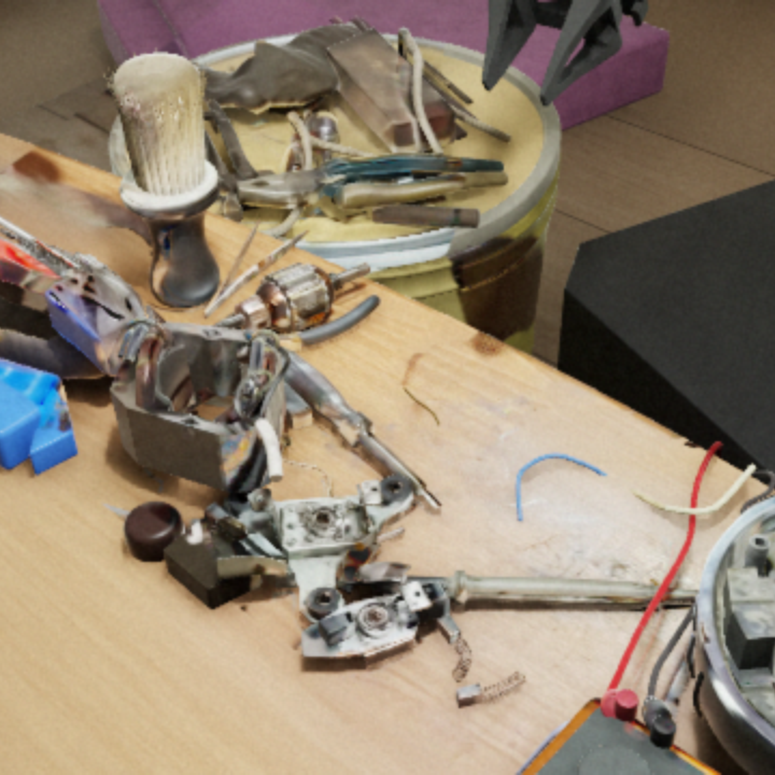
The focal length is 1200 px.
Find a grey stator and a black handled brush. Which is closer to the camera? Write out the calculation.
Grey stator: at (237, 446), depth ≈ 55.7 cm
Black handled brush: at (164, 117), depth ≈ 63.4 cm
Comparison: 55.7 < 63.4
Closer to the camera: grey stator
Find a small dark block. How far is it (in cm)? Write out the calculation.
Pixel: (205, 565)
Endpoints: (201, 600), (260, 535)
Size in pixels = √((260 − 201)² + (600 − 535)²) = 88 px
Physical size ≈ 3.9 cm
Distance from the camera = focal length × physical size / size in pixels = 1200 × 3.9 / 88 = 53.2 cm
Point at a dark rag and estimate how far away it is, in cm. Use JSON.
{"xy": [298, 82], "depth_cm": 104.8}
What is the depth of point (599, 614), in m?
0.539
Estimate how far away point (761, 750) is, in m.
0.424
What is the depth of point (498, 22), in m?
0.802
